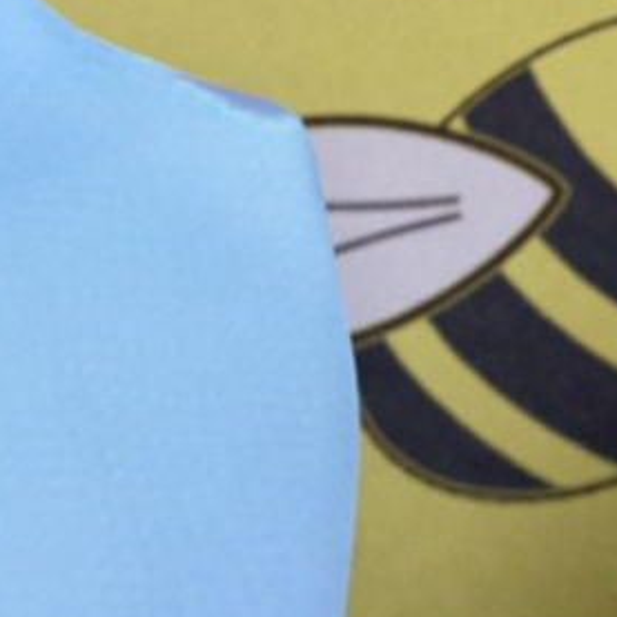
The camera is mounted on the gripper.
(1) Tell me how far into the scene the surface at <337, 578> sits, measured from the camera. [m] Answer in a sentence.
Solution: The surface at <337, 578> sits about 0.138 m away.
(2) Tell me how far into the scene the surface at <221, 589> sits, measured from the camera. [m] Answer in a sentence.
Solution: The surface at <221, 589> sits about 0.133 m away.
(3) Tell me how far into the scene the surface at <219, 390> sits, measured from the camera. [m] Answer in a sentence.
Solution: The surface at <219, 390> sits about 0.144 m away.
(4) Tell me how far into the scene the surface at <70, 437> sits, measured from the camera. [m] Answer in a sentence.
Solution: The surface at <70, 437> sits about 0.138 m away.
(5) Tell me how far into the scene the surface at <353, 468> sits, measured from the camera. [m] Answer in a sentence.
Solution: The surface at <353, 468> sits about 0.146 m away.
